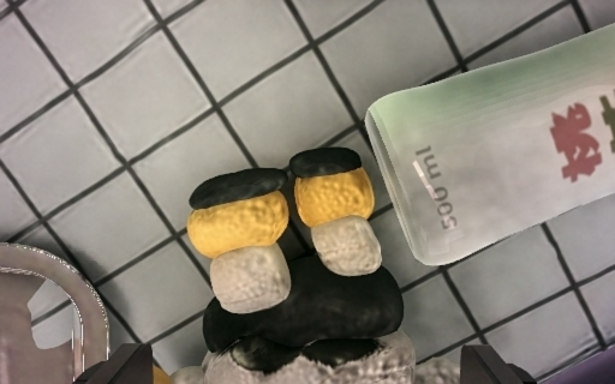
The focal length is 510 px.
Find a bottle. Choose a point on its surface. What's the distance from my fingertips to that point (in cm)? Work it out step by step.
Where the fingertips would meet: pixel (306, 367), depth ≈ 14.8 cm
Bottle: pixel (443, 136), depth ≈ 15.4 cm
Forward = object depth - fingertip depth = 15.4 - 14.8 = 0.6 cm
Right of the fingertips ≈ 4.1 cm
Down from the fingertips ≈ -6.8 cm
Straight-line distance = √(forward² + right² + down²) = √(0.6² + 4.1² + (-6.8)²) = 8.0 cm
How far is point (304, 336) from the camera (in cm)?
17.8
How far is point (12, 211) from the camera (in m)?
0.221
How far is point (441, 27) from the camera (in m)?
0.196
